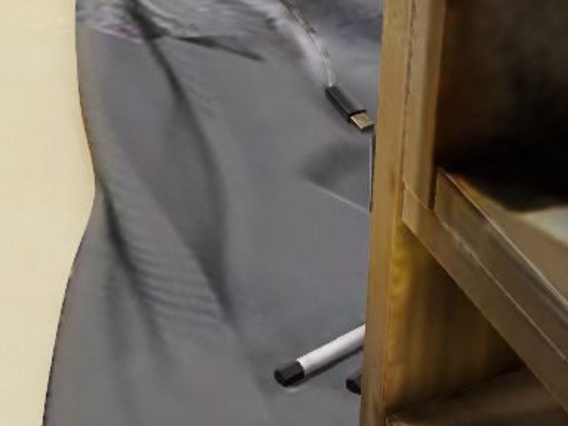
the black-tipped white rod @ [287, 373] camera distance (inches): 20.2
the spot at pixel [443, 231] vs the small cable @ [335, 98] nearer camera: spot at pixel [443, 231]
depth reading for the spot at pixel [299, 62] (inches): 27.0
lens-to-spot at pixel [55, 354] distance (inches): 20.6
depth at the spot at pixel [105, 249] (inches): 22.3
